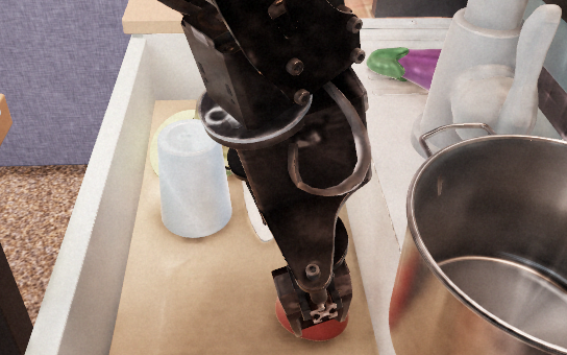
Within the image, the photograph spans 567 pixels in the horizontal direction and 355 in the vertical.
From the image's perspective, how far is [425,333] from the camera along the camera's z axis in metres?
0.173

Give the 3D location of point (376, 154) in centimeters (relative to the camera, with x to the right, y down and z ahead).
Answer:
(5.1, -1.3, 29.8)

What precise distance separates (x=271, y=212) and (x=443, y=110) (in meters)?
0.122

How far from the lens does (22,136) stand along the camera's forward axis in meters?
0.991

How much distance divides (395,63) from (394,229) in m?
0.127

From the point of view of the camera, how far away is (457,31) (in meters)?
0.256

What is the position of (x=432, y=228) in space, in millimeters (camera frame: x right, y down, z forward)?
(60, 20, 222)

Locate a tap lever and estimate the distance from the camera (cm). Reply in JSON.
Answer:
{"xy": [509, 114], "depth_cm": 23.1}

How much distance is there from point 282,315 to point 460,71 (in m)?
0.157

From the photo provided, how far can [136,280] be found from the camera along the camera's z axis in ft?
1.083

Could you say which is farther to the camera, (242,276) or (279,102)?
(242,276)

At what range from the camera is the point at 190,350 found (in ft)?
0.968

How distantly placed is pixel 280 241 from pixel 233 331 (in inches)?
5.00

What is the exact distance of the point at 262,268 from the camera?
0.339 metres

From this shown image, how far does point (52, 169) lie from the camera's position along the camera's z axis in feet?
3.550

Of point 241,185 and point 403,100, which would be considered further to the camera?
point 241,185

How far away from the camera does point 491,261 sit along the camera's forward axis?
0.239 m

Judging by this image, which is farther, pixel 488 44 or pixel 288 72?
pixel 488 44
